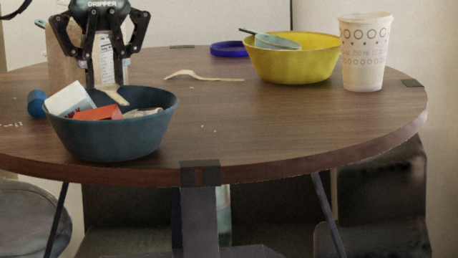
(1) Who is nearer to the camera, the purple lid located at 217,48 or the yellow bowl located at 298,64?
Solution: The yellow bowl
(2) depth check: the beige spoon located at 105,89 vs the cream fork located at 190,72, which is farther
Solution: The cream fork
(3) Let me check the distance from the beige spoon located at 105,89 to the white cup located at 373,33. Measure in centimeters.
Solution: 45 centimeters
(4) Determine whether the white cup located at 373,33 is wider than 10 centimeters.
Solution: No
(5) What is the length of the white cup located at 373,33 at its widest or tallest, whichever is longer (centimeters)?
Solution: 14 centimeters
